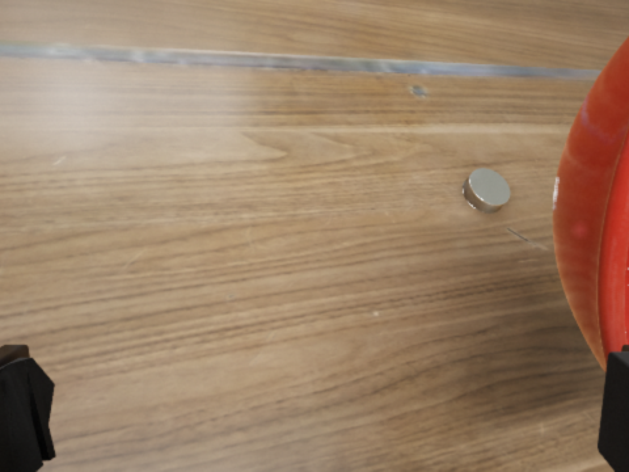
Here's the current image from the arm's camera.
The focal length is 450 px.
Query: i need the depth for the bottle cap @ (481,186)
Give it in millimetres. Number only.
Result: 359
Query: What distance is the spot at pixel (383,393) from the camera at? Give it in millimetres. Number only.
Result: 274
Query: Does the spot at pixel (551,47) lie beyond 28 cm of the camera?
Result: yes
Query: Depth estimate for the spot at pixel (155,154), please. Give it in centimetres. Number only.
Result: 32.8
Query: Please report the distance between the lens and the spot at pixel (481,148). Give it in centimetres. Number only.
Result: 40.1
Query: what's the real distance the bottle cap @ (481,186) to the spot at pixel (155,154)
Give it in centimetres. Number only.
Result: 25.2
